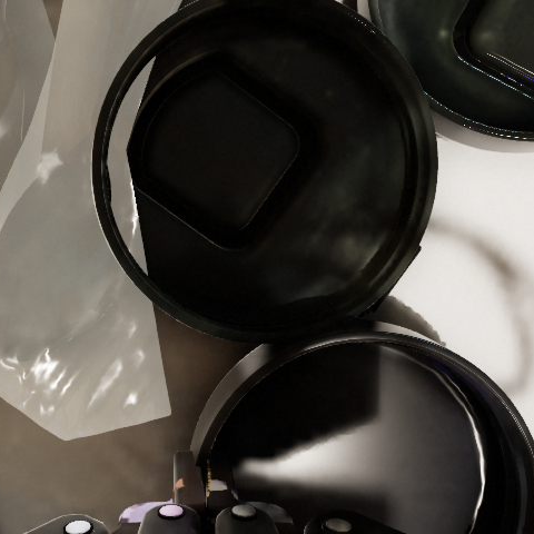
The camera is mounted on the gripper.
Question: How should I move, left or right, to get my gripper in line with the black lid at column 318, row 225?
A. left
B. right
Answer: B

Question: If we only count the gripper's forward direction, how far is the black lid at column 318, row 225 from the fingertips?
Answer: 8mm.

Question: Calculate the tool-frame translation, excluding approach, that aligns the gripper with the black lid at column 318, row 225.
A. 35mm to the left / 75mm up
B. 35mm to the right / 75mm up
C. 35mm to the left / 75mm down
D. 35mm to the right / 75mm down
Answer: B

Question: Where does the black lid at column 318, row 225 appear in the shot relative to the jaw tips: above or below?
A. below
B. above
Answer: B

